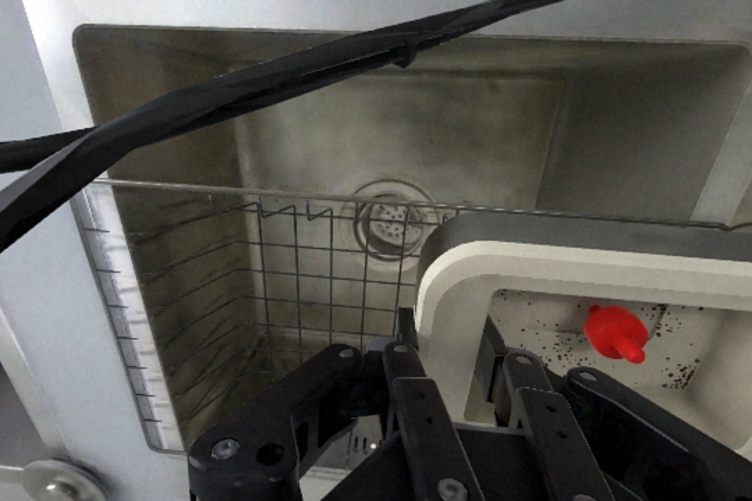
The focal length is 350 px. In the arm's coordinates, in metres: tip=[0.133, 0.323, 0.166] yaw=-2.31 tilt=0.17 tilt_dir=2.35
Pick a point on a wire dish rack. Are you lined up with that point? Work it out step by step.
Wire dish rack: at (726, 227)
Where the gripper would land: (420, 196)
Error right in the image ≈ 0.154 m
Error up in the image ≈ 0.046 m, ignoring height (the point only appears below the landing spot because of the viewpoint)
Image right, in the arm's axes = (cos(yaw), sin(yaw)) = (cos(-2.31), sin(-2.31)) = (-0.674, -0.739)
Image up, in the arm's axes = (-sin(yaw), cos(yaw)) = (0.739, -0.674)
Move = error right * image right + error up * image up = 0.154 * (-0.674, -0.739) + 0.046 * (0.739, -0.674) = (-0.070, -0.145) m
New position = tip + move = (0.133, 0.323) + (-0.070, -0.145) = (0.063, 0.178) m
Length of the move = sqrt((-0.070)^2 + (-0.145)^2) = 0.161 m
Lined up (within 0.02 m)? 0.161 >= 0.02, so no
